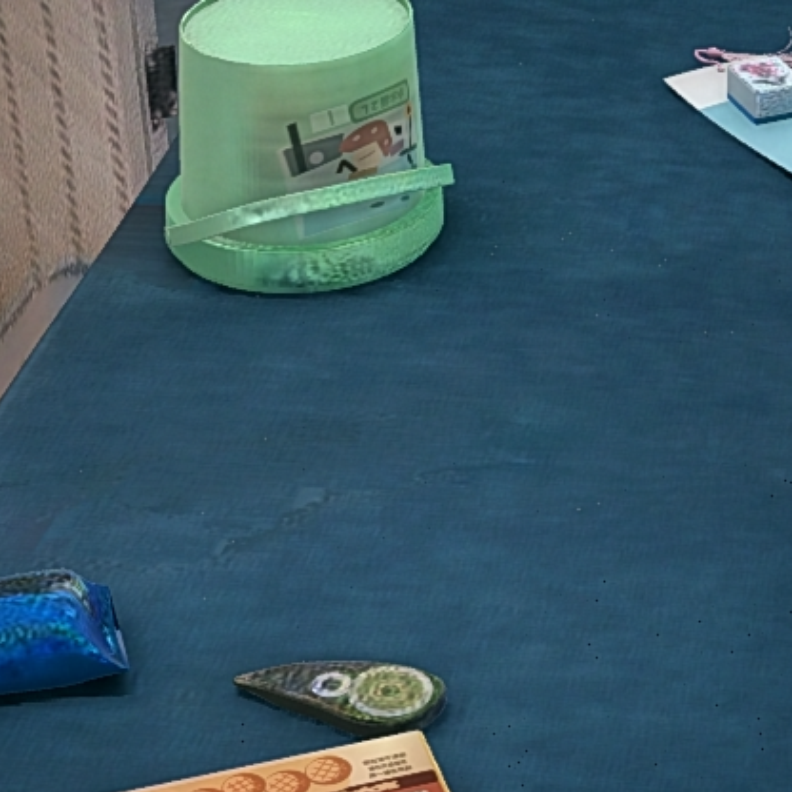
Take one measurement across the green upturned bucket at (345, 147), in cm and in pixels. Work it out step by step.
Actual size ≈ 12.6 cm
Edge pixels: (181, 146), (422, 146)
Size in the image = 422 - 181 = 241 px
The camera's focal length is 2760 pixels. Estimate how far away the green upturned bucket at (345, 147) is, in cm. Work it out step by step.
Depth = focal length × actual size / size in the image = 2760 × 12.6 / 241 = 144.3 cm
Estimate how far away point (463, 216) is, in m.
1.498
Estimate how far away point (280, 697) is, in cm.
111.8
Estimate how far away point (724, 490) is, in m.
1.242
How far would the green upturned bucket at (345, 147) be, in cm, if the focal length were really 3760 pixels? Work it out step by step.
Depth = focal length × actual size / size in the image = 3760 × 12.6 / 241 = 196.6 cm
